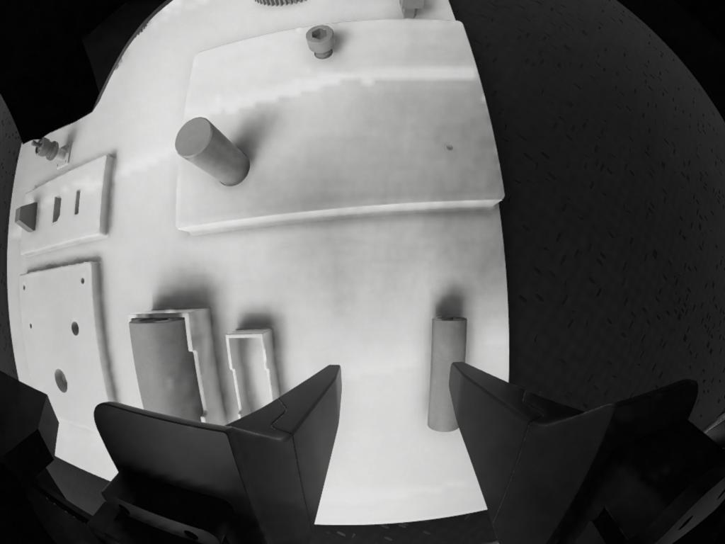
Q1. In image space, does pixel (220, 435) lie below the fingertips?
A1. yes

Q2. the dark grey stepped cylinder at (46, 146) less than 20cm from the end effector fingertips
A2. no

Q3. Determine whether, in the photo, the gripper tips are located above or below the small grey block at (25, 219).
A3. below

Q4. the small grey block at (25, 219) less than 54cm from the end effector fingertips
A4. yes

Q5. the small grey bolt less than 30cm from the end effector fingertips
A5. yes

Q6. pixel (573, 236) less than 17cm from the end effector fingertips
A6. yes

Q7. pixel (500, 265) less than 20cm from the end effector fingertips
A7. yes

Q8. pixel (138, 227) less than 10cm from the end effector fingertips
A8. no

